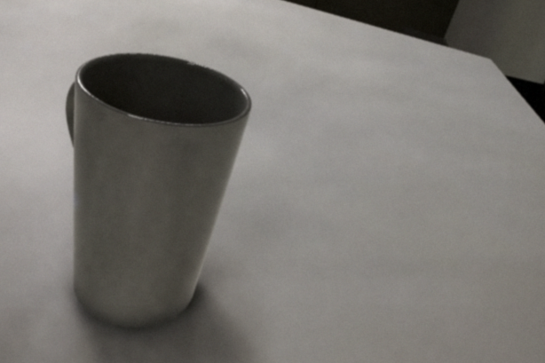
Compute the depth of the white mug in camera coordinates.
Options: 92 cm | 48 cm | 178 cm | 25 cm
25 cm
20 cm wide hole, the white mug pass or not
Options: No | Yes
Yes
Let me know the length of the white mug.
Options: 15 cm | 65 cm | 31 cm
15 cm
